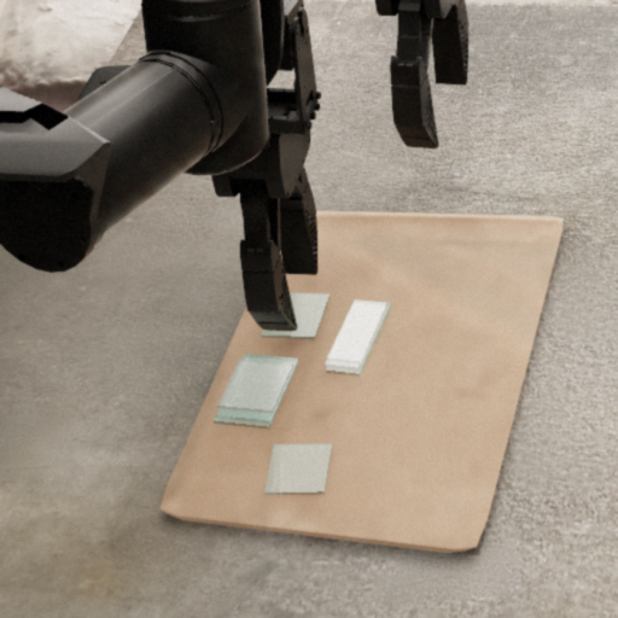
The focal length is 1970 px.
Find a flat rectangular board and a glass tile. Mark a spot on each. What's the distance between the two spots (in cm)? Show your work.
Flat rectangular board: at (433, 418), depth ≈ 146.6 cm
Glass tile: at (303, 466), depth ≈ 144.2 cm
Gap in the image plane ≈ 10.3 cm
Depth gap = 146.6 − 144.2 = 2.4 cm
Distance = √(gap in the image plane² + depth gap²) = √(10.3² + 2.4²) = 10.6 cm
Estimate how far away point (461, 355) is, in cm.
151.6
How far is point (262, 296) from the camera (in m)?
1.479
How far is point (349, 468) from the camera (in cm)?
143.7
